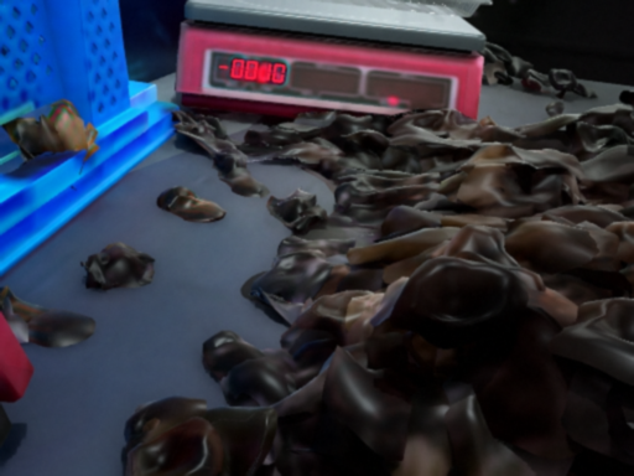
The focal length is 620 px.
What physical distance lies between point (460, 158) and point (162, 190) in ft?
0.711

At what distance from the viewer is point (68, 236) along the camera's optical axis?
382 millimetres

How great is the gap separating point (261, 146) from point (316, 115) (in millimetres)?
70

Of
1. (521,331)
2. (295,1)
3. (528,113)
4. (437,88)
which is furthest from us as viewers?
(528,113)

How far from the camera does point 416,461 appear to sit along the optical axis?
211mm

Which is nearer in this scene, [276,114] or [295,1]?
[276,114]

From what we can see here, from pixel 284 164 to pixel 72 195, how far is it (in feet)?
0.601

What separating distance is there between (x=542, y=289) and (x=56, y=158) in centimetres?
31.1

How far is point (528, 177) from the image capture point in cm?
35.7

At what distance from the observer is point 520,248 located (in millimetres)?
292

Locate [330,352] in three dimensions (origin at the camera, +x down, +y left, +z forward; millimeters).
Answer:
(51, -6, 274)

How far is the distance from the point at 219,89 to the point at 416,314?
0.453 m

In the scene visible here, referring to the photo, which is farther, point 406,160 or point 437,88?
point 437,88

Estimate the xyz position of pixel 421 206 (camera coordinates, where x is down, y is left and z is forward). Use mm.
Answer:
(-20, -66, 391)

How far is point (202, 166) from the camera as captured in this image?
1.665 feet

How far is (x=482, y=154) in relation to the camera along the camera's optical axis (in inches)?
14.87

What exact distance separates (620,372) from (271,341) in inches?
6.57

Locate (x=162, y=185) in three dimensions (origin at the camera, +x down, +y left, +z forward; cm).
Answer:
(-3.9, 11.6, 46.6)

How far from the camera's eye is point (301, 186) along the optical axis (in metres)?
0.482

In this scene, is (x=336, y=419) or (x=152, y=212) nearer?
(x=336, y=419)

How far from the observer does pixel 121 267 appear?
339 mm

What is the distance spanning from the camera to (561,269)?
276 mm

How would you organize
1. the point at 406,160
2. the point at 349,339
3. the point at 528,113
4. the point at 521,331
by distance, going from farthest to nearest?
the point at 528,113
the point at 406,160
the point at 349,339
the point at 521,331
